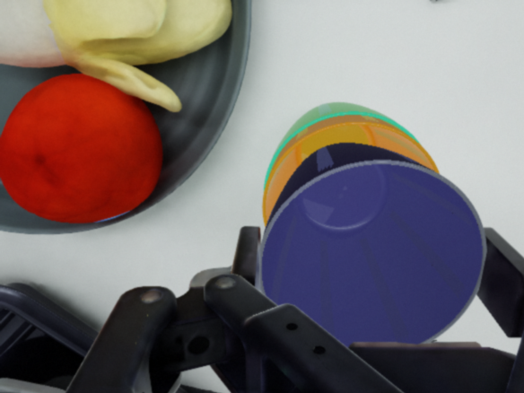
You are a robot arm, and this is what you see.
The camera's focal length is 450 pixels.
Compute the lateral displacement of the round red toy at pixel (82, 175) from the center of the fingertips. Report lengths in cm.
Left: 12 centimeters.

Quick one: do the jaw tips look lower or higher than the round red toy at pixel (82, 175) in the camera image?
Lower.

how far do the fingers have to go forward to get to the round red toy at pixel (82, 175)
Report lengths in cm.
4 centimeters.

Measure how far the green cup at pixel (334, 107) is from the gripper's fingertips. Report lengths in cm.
7 centimeters.

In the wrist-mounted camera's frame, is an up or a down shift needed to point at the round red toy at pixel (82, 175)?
Up.

